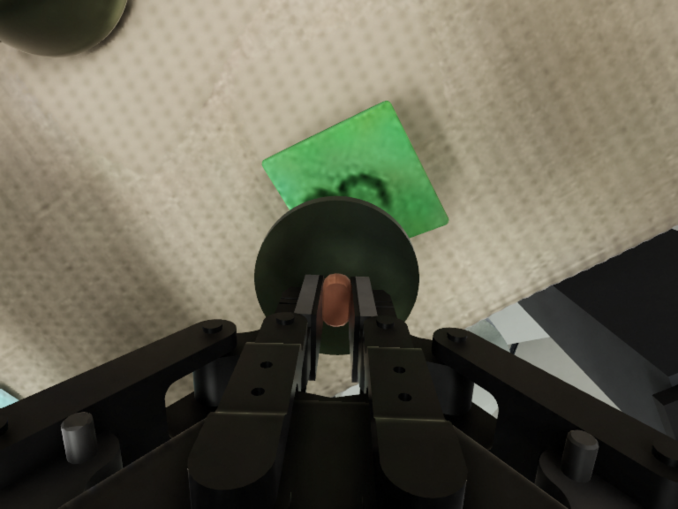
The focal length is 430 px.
Question: What is the Euclidean distance between the spot at column 187, row 56 and the spot at column 331, row 377 (cm)? A rough figure will do.
Answer: ~23 centimeters

Question: What is the Euclidean distance between the spot at column 534, row 113 and the spot at column 307, row 338 (cm)? A rough figure will do.
Answer: ~22 centimeters

Question: What is the Euclidean distance between the spot at column 101, row 6 and the spot at column 509, row 385 (cm)? A rough figure will do.
Answer: ~26 centimeters

Question: Checking: how far is the spot at column 509, row 385 from my camera right now (cm)? A rough figure will do.
Answer: ~9 centimeters

